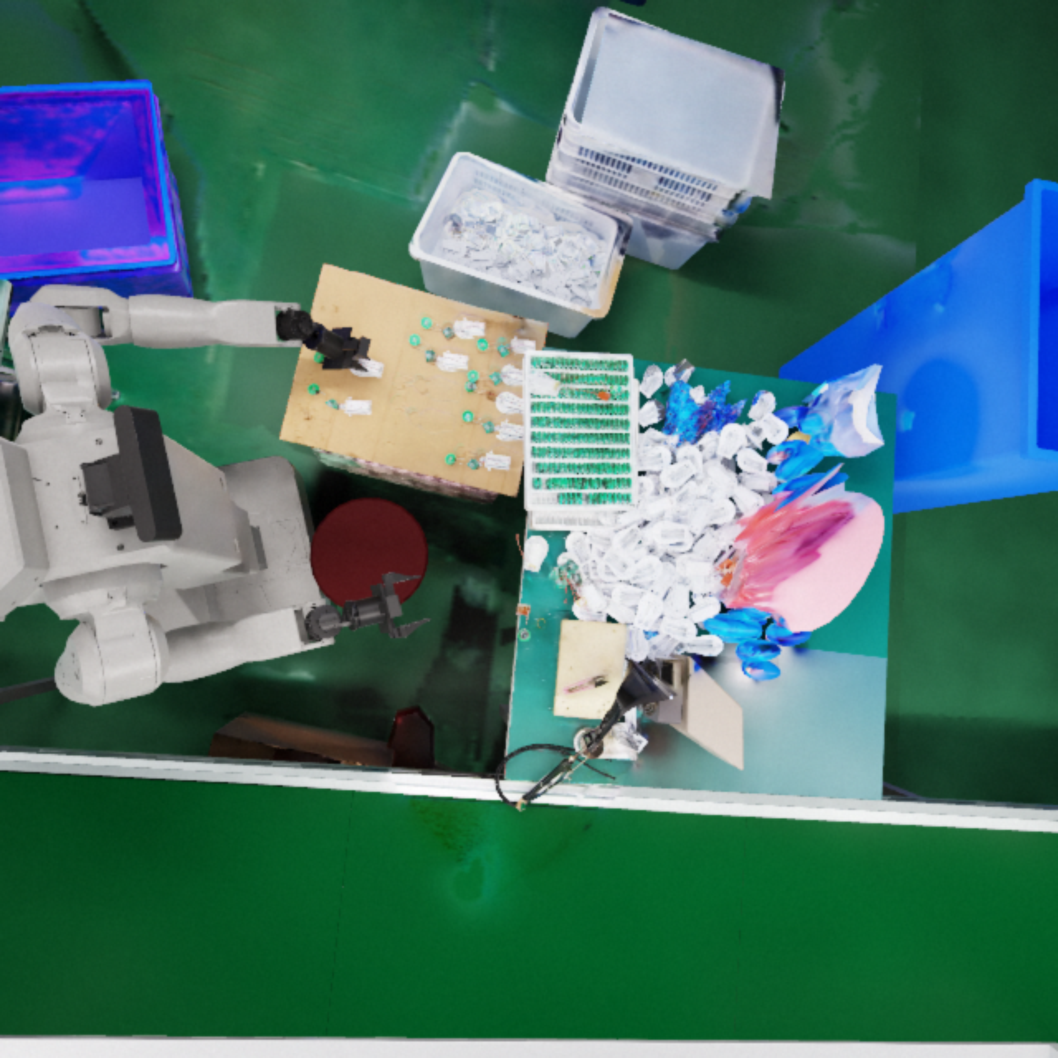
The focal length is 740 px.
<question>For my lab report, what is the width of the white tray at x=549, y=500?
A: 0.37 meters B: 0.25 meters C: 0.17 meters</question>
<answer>B</answer>
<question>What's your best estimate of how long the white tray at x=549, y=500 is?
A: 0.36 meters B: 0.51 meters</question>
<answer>A</answer>
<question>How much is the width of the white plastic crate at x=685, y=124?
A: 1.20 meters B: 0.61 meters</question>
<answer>B</answer>
